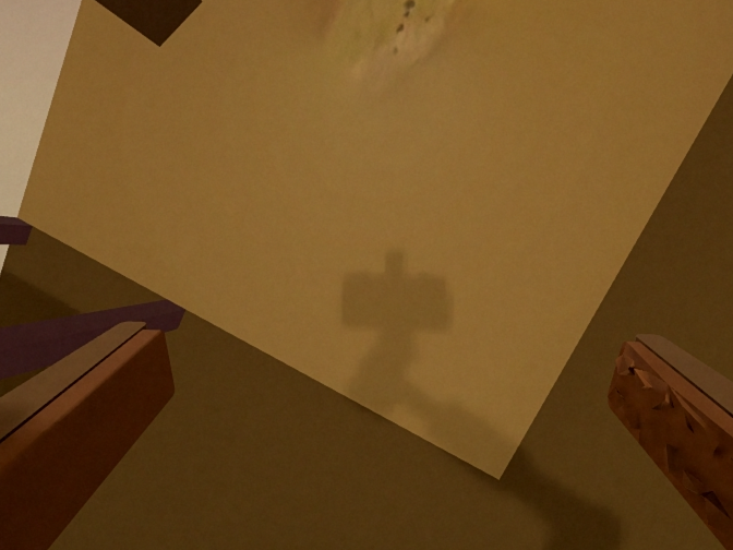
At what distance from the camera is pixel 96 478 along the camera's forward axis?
0.164ft

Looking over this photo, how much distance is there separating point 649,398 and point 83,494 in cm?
7.4

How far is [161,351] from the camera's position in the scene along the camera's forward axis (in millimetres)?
64

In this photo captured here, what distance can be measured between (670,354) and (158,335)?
0.08 m

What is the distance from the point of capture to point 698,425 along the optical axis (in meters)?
0.05

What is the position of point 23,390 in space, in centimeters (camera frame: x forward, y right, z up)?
(4.9, -4.0, -1.4)

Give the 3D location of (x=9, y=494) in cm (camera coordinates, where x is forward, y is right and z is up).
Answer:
(3.8, -3.3, -2.1)

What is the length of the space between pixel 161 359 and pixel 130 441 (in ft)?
0.04

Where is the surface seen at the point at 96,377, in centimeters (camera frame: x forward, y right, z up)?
(5.2, -3.4, -1.3)

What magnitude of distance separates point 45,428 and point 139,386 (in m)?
0.02

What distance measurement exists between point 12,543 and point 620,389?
7.8cm

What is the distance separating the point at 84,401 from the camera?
48 mm

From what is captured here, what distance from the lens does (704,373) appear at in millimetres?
52

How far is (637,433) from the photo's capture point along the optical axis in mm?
57

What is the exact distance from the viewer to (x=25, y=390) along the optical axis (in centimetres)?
4.9

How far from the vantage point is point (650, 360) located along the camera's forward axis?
5.7 centimetres

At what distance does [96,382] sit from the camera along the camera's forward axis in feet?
0.17

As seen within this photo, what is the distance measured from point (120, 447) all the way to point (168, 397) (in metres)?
0.01
